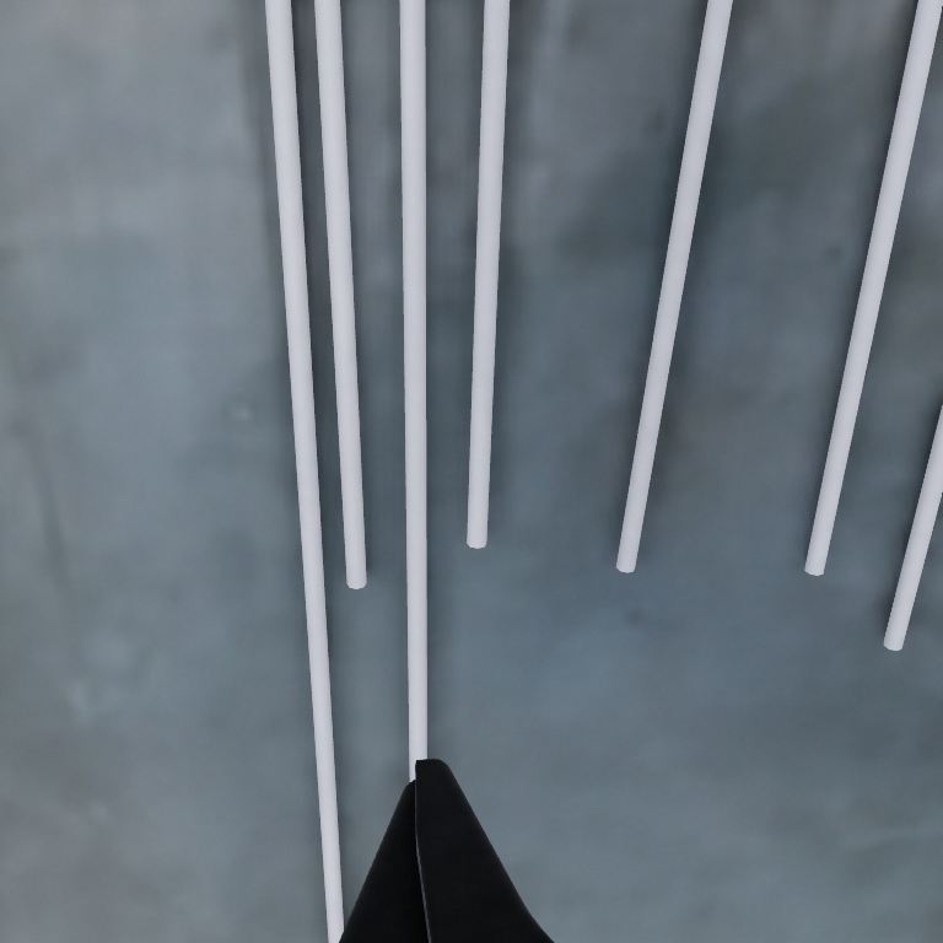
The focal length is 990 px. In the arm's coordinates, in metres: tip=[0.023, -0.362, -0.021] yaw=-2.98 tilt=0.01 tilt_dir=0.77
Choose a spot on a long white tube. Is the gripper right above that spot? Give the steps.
Long white tube: at (330, 68)
Spot straight below the gripper: (424, 675)
Gap right in the image ≈ -0.007 m
Gap up in the image ≈ 0.075 m
Image right, in the arm's axes = (cos(yaw), sin(yaw)) = (cos(-2.98), sin(-2.98)) = (-0.987, -0.161)
Image up, in the arm's axes = (-sin(yaw), cos(yaw)) = (0.161, -0.987)
Move = gap right · image right + gap up · image up = -0.007 · (-0.987, -0.161) + 0.075 · (0.161, -0.987) = (0.019, -0.073) m
Target = tip + move = (0.023, -0.362) + (0.019, -0.073) = (0.042, -0.435) m
Length of the move = √(0.019² + (-0.073)²) = 0.075 m
Lined up (within 0.02 m)? 0.075 ≥ 0.02, so no
